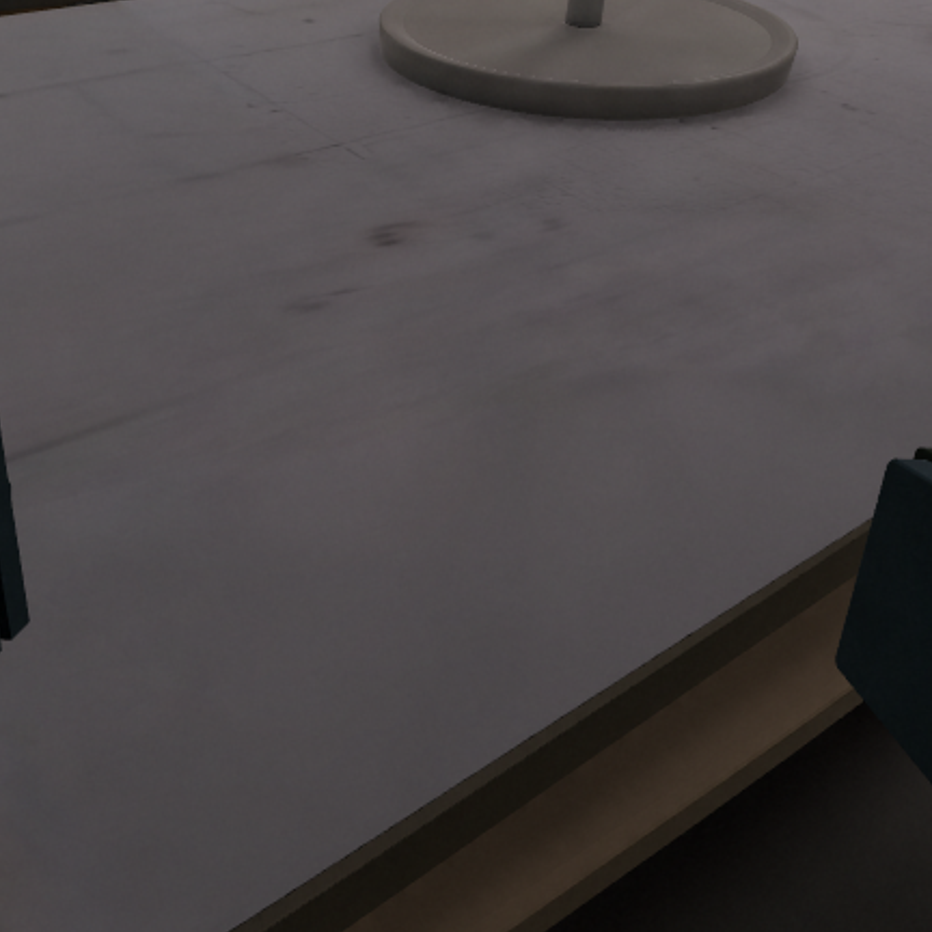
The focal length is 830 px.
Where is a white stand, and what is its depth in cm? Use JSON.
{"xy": [464, 44], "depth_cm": 39.5}
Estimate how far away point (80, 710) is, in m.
0.146
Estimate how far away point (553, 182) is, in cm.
30.9
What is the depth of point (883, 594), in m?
0.077
